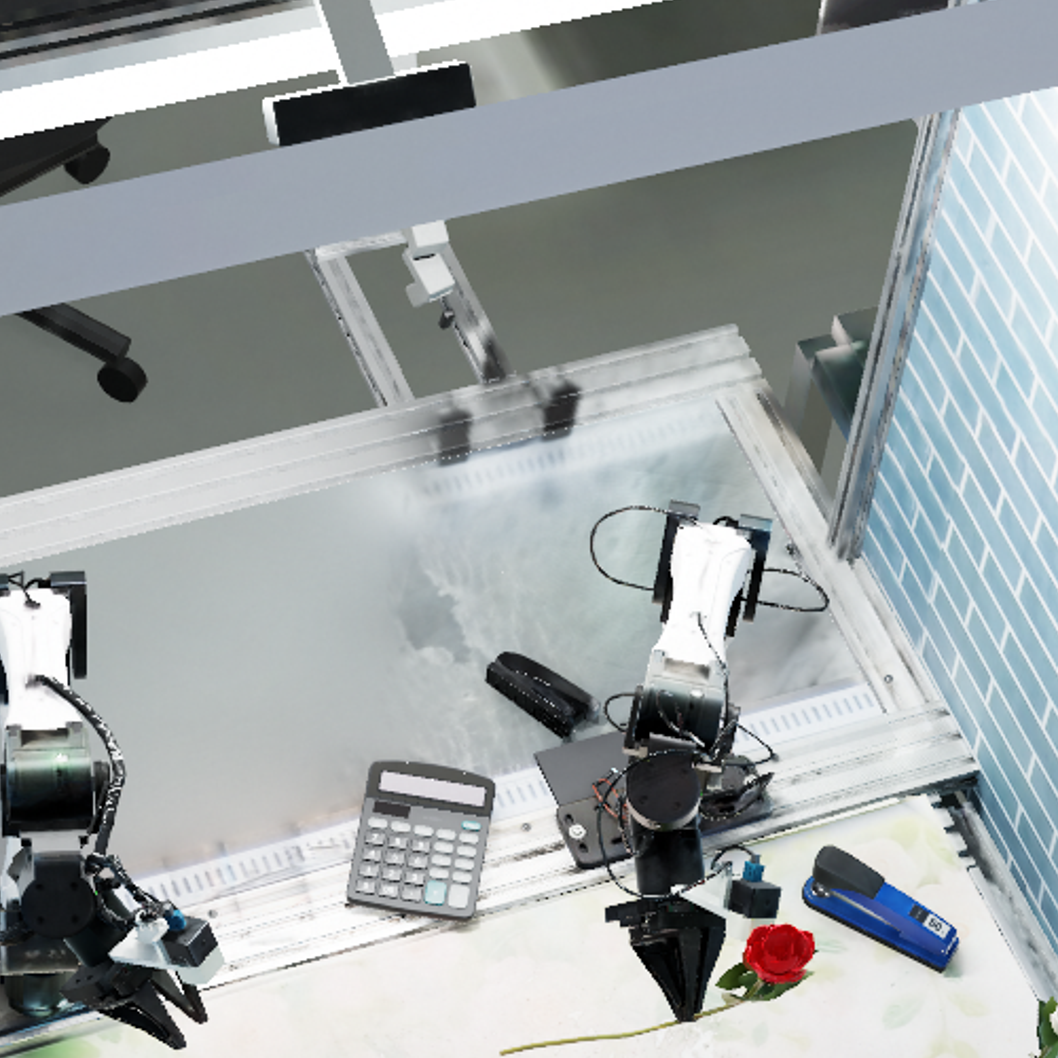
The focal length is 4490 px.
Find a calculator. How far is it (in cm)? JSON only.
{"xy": [422, 851], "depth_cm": 415.2}
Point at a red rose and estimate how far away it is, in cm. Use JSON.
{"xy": [769, 965], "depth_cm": 349.3}
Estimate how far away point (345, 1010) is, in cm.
406.7
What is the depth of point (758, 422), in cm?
455.7
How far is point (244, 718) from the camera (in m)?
4.243
